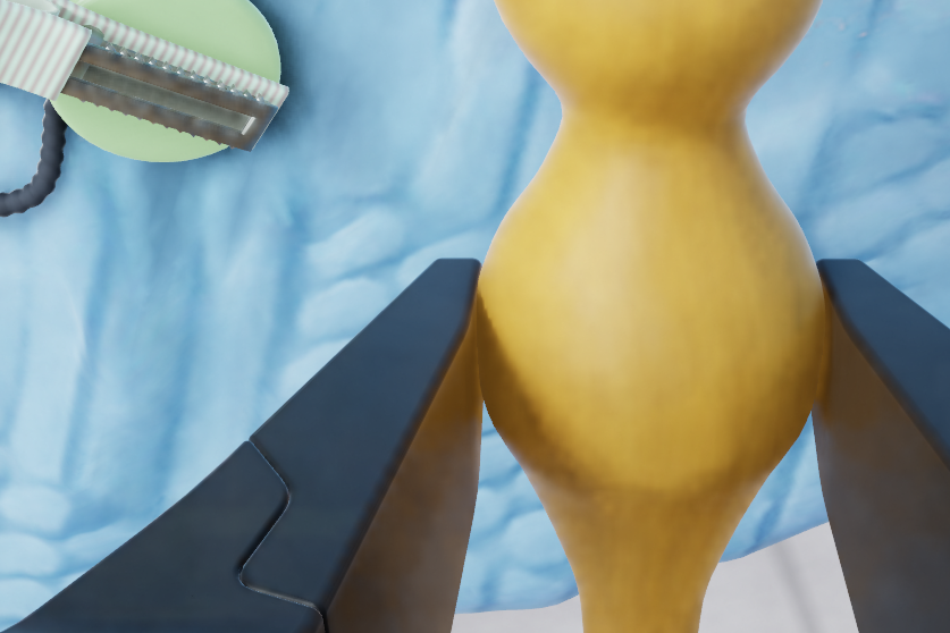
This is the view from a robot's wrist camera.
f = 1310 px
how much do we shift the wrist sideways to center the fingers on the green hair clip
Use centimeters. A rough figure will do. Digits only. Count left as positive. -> +5
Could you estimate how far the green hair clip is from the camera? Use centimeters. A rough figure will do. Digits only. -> 14
